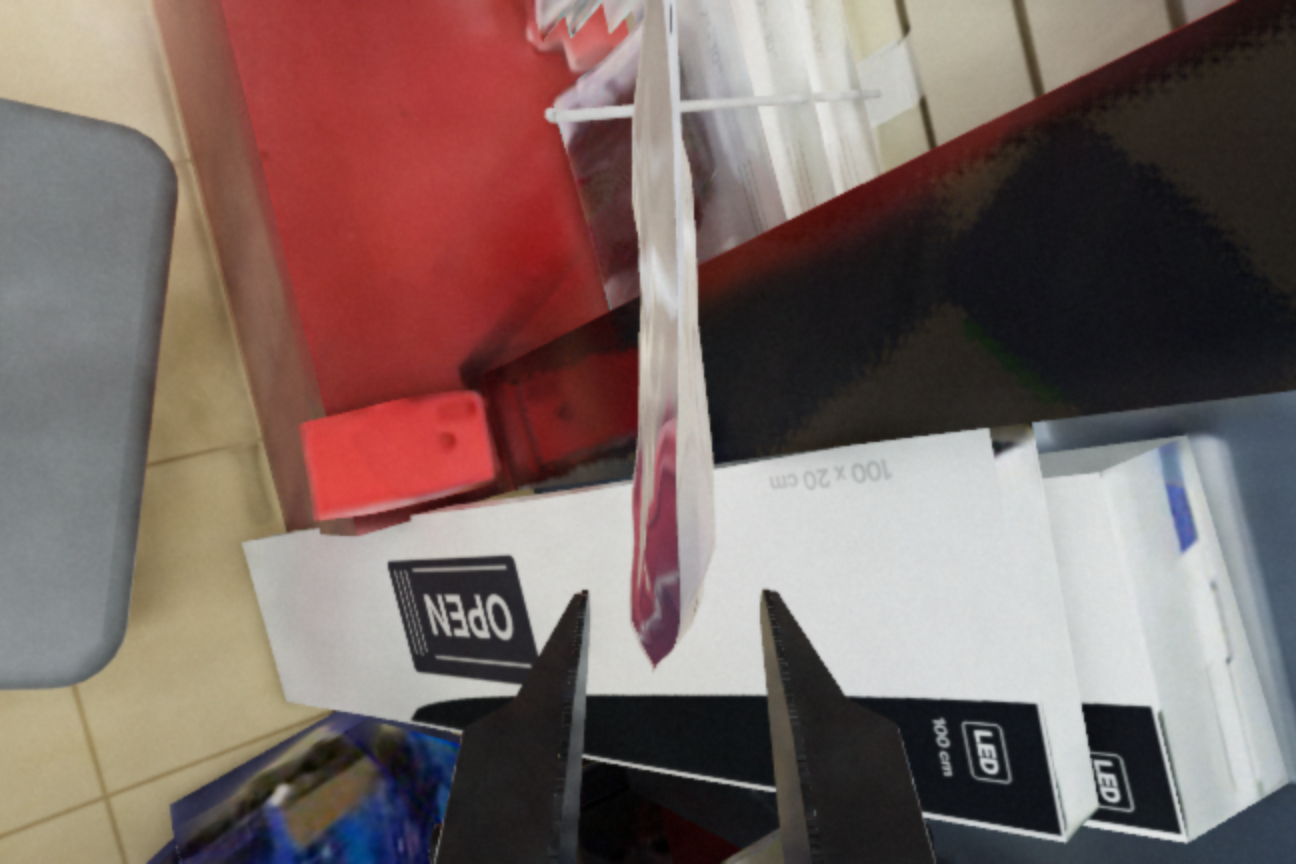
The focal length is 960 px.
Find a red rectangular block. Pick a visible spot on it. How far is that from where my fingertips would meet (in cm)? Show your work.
Where the fingertips would meet: pixel (675, 599), depth ≈ 15.2 cm
Red rectangular block: pixel (363, 441), depth ≈ 83.2 cm
Ahead = object depth - fingertip depth = 83.2 - 15.2 = 68.0 cm
Right of the fingertips ≈ -25.8 cm
Down from the fingertips ≈ -1.9 cm
Straight-line distance = sqrt(ahead^2 + right^2 + down^2) = sqrt(68.0^2 + (-25.8)^2 + (-1.9)^2) = 72.8 cm
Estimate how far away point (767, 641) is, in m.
0.143
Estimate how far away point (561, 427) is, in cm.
79.0
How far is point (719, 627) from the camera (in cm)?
61.8
